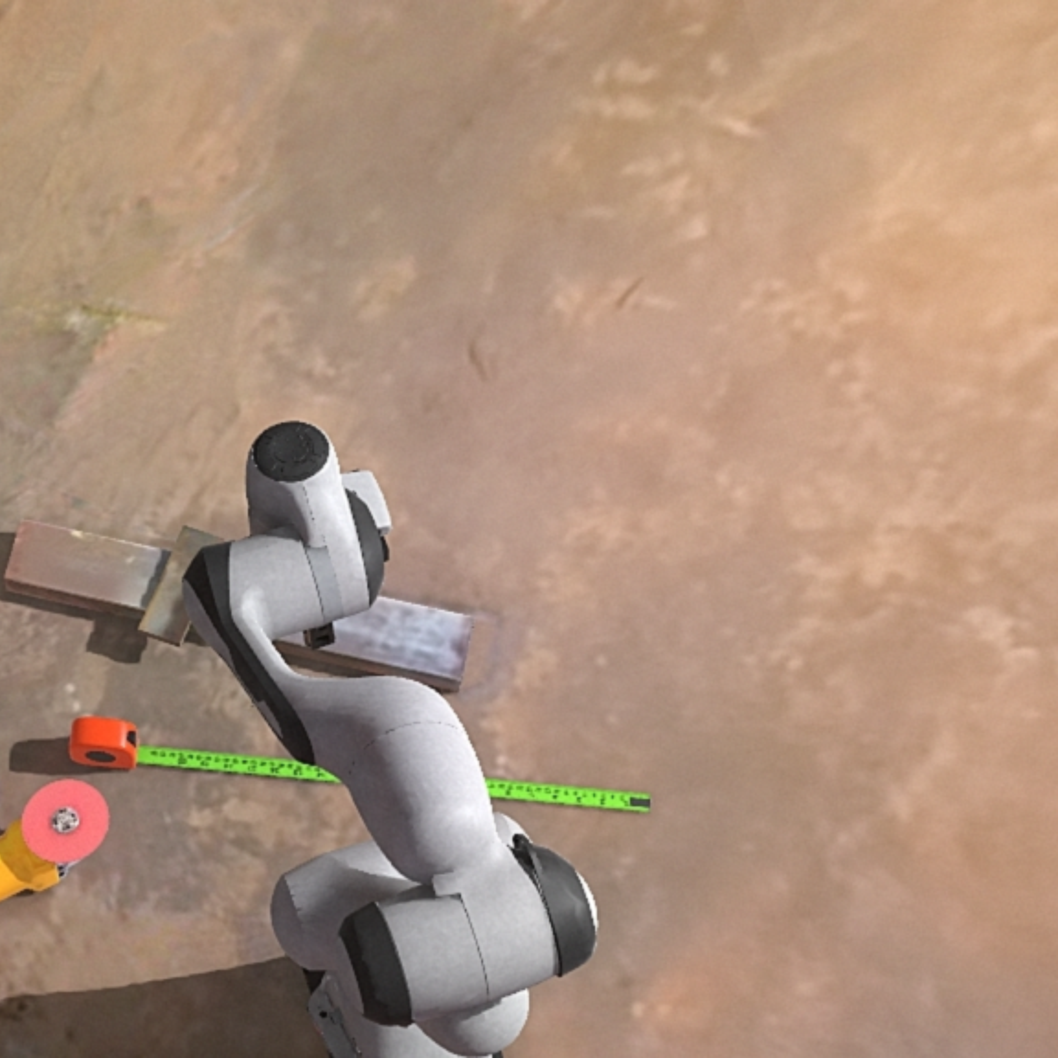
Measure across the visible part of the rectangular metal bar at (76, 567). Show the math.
True span ≈ 16.7 cm
Opposite edges: (11, 553), (156, 585)
Span in the image = √((156 - 11)² + (585 - 553)²) = 148 px
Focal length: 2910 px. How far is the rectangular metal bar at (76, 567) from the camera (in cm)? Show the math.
Distance from the camera = focal length × true span / span in the image = 2910 × 16.7 / 148 = 328.4 cm
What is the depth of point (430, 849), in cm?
236.5
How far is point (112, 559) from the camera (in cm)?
324.8
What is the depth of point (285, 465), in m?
2.60
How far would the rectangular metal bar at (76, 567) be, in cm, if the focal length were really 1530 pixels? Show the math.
Distance from the camera = focal length × true span / span in the image = 1530 × 16.7 / 148 = 172.6 cm
